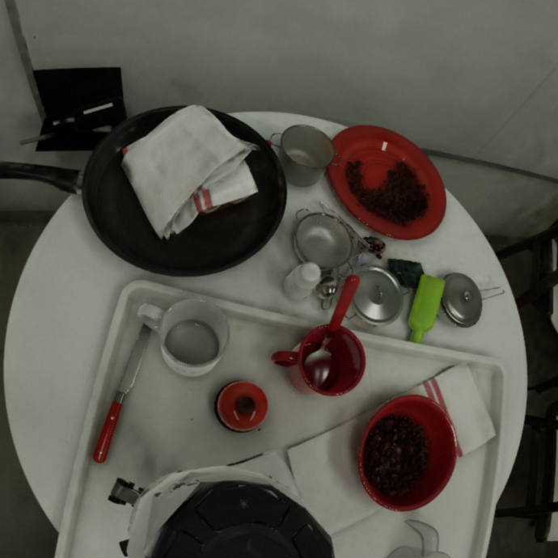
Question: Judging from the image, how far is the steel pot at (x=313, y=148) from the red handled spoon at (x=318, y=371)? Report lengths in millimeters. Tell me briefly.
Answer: Approximately 390 millimetres.

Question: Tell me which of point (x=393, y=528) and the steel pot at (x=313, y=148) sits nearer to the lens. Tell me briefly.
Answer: It looks like point (x=393, y=528) is nearer.

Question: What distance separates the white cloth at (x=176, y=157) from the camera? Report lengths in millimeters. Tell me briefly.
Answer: Its depth is about 541 millimetres.

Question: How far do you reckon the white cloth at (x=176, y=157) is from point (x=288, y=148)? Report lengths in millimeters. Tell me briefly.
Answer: Roughly 229 millimetres.

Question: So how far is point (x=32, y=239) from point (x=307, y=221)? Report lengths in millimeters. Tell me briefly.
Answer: Around 1105 millimetres.

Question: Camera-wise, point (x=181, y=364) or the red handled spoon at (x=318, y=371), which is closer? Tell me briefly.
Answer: Point (x=181, y=364) is closest.

